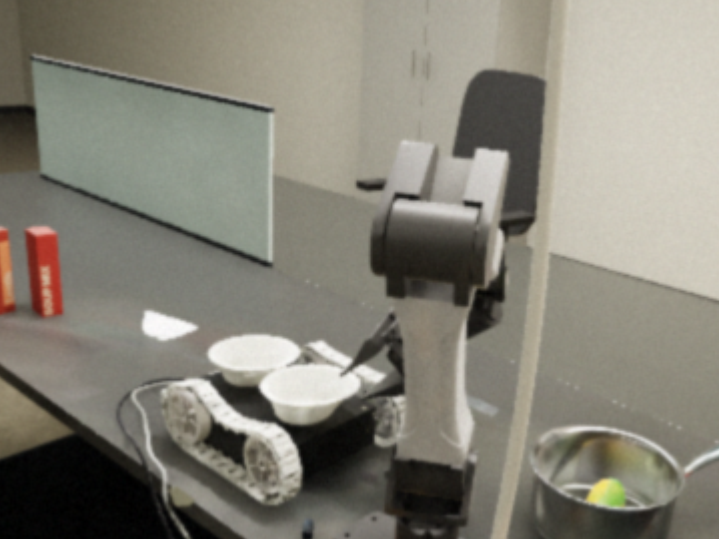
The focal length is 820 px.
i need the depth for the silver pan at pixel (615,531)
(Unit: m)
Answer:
0.86 m
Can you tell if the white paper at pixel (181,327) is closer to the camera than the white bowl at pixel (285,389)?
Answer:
nope
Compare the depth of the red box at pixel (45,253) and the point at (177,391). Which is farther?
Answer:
the red box at pixel (45,253)
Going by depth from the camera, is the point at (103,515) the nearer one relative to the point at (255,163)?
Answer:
yep
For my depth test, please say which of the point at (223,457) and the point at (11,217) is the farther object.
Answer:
the point at (11,217)
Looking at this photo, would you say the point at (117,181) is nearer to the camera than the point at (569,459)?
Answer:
nope
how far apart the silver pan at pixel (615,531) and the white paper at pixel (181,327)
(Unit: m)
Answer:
0.88 m
